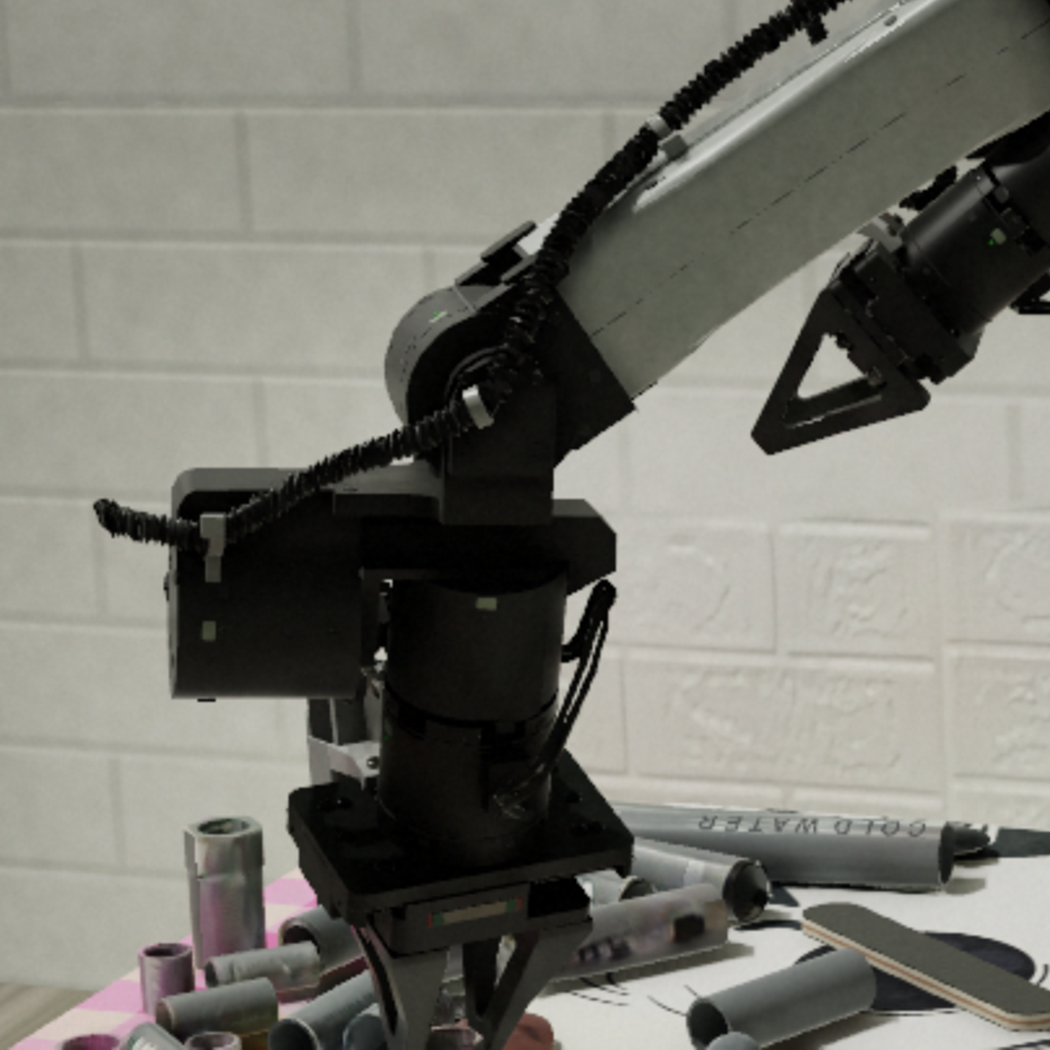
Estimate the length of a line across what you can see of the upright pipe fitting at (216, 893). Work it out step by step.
Real size: about 3.2 cm
Endpoints: (189, 894), (264, 892)
Size in the image = sqrt((264 - 189)^2 + (894 - 892)^2) = 75 px
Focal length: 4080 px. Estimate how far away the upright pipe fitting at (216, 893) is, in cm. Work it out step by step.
Depth = focal length * real size / size in the image = 4080 * 3.2 / 75 = 174.1 cm
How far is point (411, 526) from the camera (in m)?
1.297
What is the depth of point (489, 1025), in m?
1.394
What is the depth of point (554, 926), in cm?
135.3
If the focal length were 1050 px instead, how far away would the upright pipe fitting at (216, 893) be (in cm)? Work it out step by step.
Depth = focal length * real size / size in the image = 1050 * 3.2 / 75 = 44.8 cm
